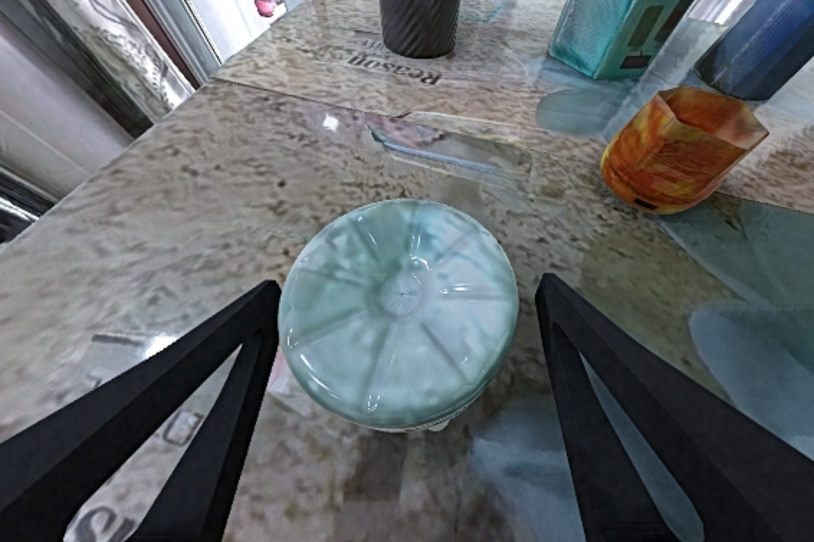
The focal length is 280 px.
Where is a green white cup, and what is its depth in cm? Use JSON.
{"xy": [400, 334], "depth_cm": 7.0}
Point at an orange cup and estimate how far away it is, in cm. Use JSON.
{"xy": [682, 135], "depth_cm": 15.1}
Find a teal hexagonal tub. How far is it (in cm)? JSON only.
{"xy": [596, 22], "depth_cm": 25.3}
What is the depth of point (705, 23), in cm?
37.1
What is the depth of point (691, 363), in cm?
14.5
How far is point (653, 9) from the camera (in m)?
0.232
